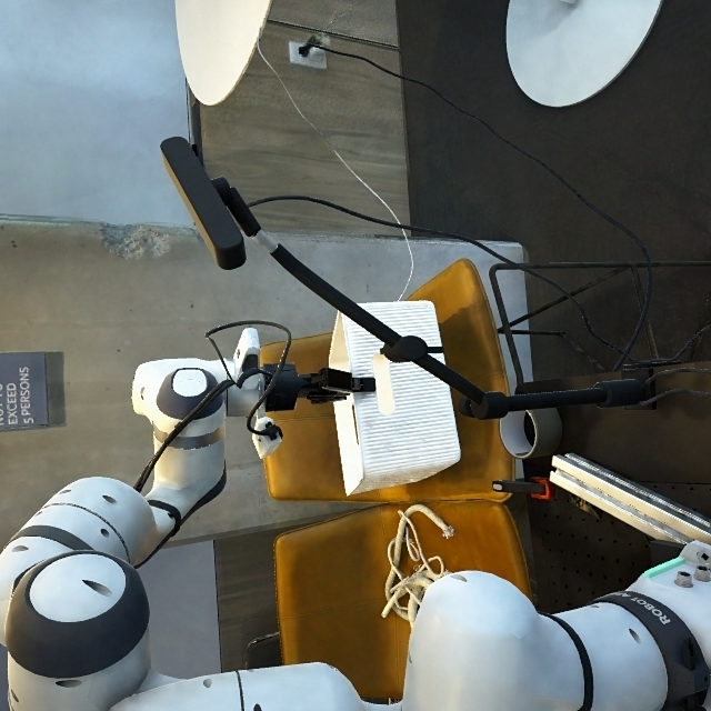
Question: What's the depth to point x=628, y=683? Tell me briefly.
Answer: Point x=628, y=683 sits 0.593 metres from the camera.

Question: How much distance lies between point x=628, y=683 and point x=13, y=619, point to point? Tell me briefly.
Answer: The actual distance between point x=628, y=683 and point x=13, y=619 is close to 0.516 metres.

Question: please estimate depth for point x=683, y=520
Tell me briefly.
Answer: Point x=683, y=520 sits 0.764 metres from the camera.

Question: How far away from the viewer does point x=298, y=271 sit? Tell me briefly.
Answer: From the lens, point x=298, y=271 is about 0.724 metres away.

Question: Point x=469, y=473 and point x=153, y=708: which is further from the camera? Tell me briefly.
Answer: As for point x=469, y=473 and point x=153, y=708, the farther away is point x=469, y=473.

